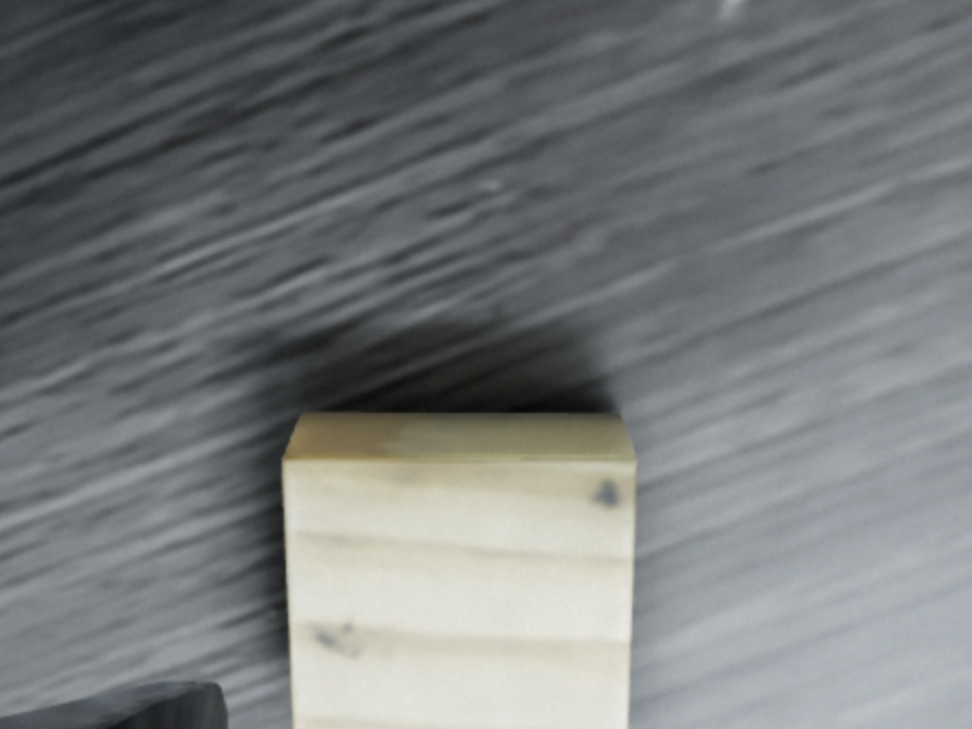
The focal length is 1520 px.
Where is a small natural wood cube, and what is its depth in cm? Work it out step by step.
Position in the image: (454, 523)
Endpoints: (286, 590), (631, 590)
Apparent size = 631 - 286 = 345 px
Physical size ≈ 3.0 cm
Depth = focal length · physical size / apparent size = 1520 · 3.0 / 345 = 13.2 cm
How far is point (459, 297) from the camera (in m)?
0.14
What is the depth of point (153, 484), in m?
0.14
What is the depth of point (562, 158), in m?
0.13
